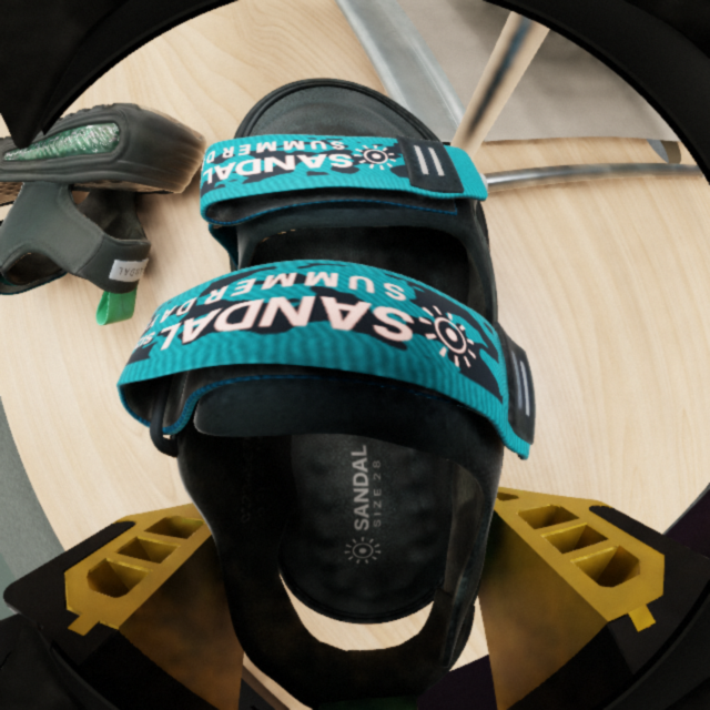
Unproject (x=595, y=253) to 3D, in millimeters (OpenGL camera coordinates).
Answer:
(130, 55, -152)

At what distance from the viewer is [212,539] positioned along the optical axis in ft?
0.20

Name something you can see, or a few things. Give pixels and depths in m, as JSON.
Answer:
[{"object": "black sandal", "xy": [385, 493], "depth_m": 0.099}]

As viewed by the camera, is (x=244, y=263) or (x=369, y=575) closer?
(x=244, y=263)

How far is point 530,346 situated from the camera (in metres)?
0.15

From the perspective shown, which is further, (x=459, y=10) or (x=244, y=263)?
(x=459, y=10)

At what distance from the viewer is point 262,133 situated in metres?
0.09

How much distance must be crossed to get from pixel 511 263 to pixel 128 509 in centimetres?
23.8

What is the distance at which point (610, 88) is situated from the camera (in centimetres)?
14.9

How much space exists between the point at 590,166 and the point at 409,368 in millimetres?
191

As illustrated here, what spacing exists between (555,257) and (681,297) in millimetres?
109

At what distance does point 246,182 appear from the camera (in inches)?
2.48

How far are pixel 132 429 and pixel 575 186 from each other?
27.2 cm

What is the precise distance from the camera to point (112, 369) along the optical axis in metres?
0.15

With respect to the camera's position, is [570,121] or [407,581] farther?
[570,121]

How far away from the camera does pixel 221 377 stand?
43 millimetres

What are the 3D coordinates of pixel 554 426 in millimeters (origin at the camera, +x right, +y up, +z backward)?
(99, -35, -151)

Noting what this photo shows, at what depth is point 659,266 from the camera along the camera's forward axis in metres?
0.15
